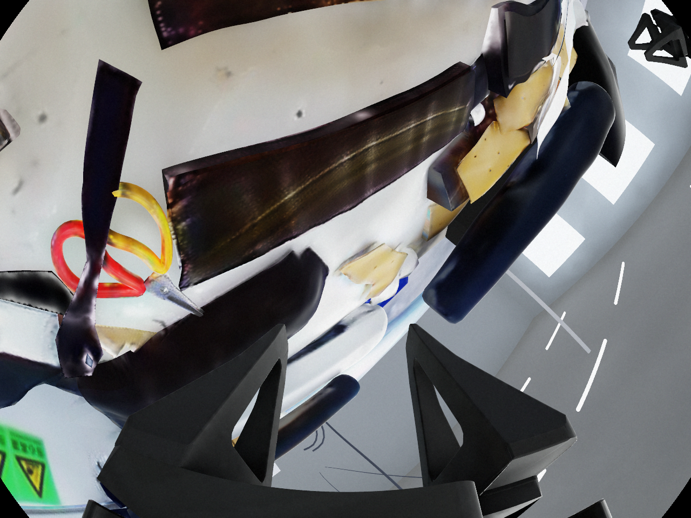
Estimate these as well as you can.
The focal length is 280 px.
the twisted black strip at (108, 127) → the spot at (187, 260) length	0.13 m
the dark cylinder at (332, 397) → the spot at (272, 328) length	0.58 m
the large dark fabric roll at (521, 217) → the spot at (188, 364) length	0.64 m
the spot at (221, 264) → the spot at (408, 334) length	0.19 m
